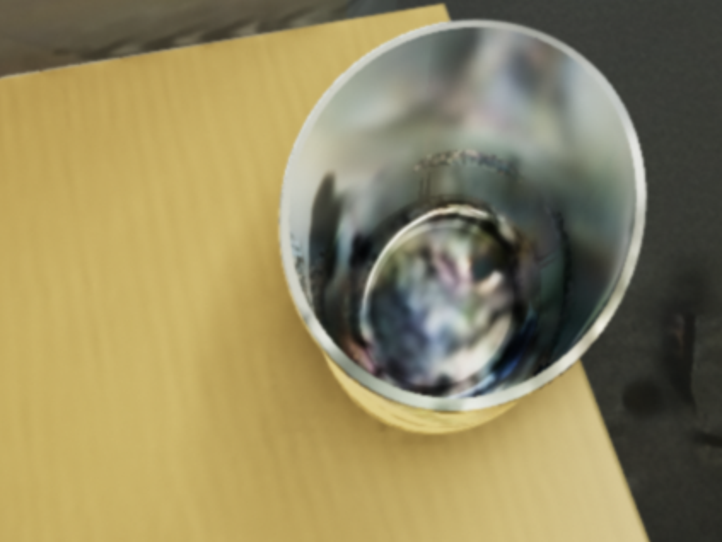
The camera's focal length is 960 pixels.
Operator: Tell me which of the point at <75, 135> and the point at <347, 459> sits nearer to the lens.
Robot: The point at <347, 459>.
Operator: I want to know how far the shiny metal cup at <483, 234> is from the camera.
Robot: 25.5 cm.
Operator: Distance of the point at <325, 387> from the lens?
Robot: 23.6 cm.
Operator: Is the point at <93, 89> nearer the camera than the point at <613, 496> is?
Robot: No.
Operator: Camera-to-point at <473, 104> range?
Robot: 23.4 cm.
